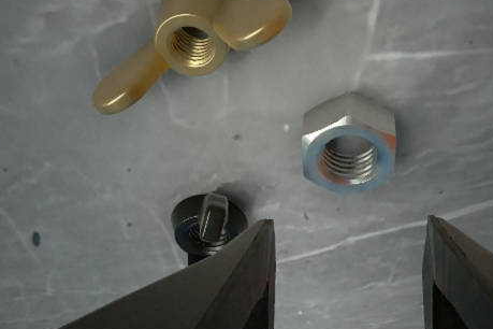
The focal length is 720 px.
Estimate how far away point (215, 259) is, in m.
0.121
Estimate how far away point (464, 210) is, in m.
0.208
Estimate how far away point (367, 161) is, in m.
0.188
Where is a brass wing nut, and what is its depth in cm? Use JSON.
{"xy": [193, 2], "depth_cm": 15.5}
